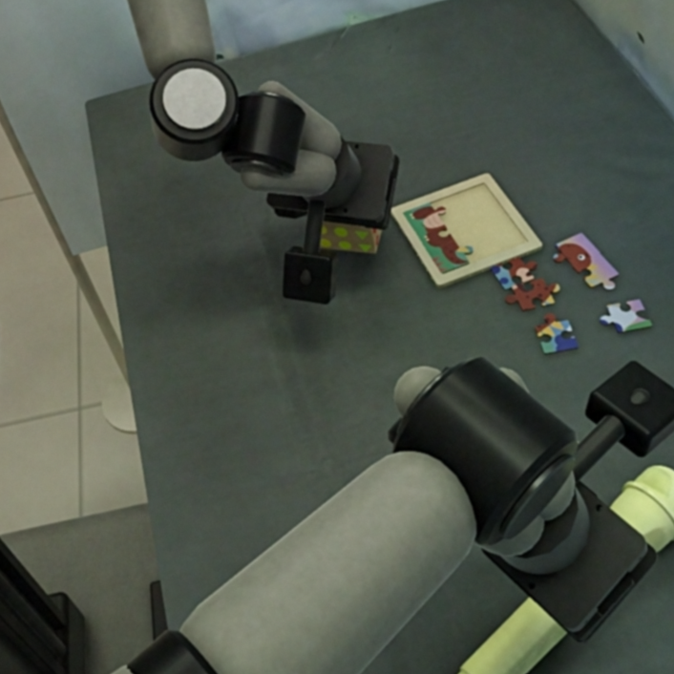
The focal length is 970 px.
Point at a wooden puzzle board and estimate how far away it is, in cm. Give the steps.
Pixel: (498, 237)
Opposite edges: (413, 249), (516, 209)
Apparent span = √((516 − 413)² + (249 − 209)²) = 110 px
Physical span ≈ 11.0 cm
Depth = focal length × physical span ÷ apparent span = 970 × 11.0 ÷ 110 = 97.0 cm
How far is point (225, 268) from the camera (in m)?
0.963
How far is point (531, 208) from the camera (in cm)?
95.7
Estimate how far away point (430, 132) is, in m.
1.051
